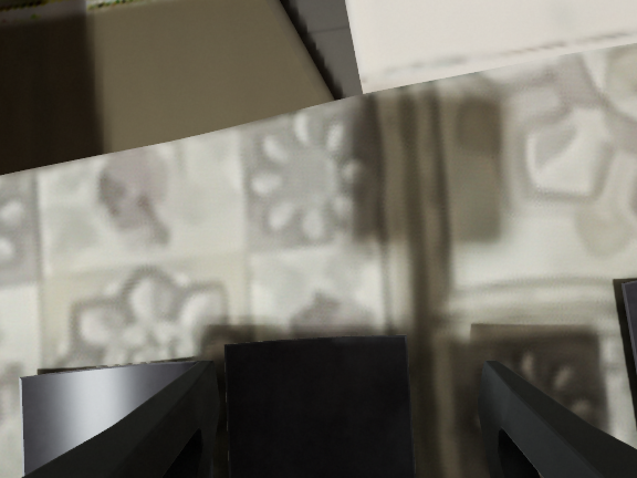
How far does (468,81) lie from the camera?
0.473ft

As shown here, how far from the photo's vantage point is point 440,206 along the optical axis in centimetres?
14.3

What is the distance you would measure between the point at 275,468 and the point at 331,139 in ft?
0.30

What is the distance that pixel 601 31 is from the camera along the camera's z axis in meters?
0.15

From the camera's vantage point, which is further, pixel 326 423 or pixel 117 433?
pixel 326 423

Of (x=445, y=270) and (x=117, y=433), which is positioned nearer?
(x=117, y=433)

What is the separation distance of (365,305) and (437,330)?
2.1 centimetres

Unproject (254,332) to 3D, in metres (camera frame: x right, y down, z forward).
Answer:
(-0.018, 0.026, 0.144)

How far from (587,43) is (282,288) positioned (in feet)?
0.39

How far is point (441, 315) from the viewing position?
0.464 feet

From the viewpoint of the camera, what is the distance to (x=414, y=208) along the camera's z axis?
0.14 meters

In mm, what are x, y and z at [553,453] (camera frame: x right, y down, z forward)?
(36, 33, 77)

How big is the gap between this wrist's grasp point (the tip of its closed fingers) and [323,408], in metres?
0.03

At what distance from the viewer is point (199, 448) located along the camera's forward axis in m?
0.10

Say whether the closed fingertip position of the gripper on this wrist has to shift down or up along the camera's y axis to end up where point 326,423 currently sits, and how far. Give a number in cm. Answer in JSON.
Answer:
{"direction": "down", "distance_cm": 1.8}

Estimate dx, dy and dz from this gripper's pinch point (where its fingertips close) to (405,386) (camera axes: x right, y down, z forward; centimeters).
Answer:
(1.6, 0.7, 1.9)

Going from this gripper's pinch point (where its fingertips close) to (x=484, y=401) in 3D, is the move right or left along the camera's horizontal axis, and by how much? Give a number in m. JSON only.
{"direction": "right", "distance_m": 0.030}

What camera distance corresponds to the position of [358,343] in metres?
0.14

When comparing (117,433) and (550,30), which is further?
(550,30)

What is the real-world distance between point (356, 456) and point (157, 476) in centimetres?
7.0

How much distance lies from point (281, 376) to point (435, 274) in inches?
2.01

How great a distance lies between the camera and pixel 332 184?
145 millimetres

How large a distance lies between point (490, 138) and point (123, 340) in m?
0.12

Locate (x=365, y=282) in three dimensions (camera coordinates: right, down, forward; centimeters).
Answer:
(1.3, 1.2, 14.3)

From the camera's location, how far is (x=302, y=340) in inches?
5.59
